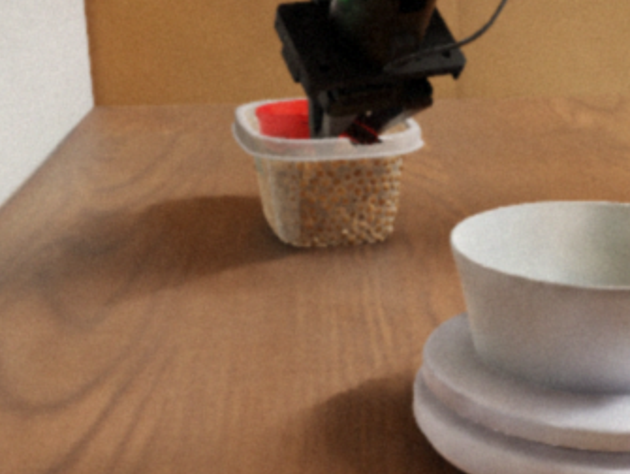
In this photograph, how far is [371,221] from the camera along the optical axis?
29.01 inches

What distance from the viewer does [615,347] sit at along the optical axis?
0.407 m

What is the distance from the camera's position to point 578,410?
1.339 ft

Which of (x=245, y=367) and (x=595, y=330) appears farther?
(x=245, y=367)

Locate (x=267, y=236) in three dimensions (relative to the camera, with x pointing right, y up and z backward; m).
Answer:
(-0.032, 0.001, -0.771)

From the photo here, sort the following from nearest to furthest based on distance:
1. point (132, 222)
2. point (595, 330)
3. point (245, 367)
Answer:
point (595, 330) < point (245, 367) < point (132, 222)

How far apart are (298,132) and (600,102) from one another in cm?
58.3

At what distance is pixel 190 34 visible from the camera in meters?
1.254

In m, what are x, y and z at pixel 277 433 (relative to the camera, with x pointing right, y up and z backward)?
(-0.016, -0.085, -0.484)

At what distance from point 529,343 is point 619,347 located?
34 millimetres

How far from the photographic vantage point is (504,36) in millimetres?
1267

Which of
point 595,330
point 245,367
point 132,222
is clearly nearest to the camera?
point 595,330

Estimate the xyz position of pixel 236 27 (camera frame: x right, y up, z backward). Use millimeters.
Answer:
(-87, 233, -1252)

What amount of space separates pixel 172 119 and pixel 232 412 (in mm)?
728

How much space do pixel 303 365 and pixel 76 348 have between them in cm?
12.1

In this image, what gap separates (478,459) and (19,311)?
319mm

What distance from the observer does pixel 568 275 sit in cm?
50.7

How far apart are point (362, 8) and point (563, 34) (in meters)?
0.704

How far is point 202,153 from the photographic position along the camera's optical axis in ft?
3.381

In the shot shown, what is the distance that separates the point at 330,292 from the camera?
657 mm

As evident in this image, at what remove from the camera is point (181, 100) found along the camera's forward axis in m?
1.279
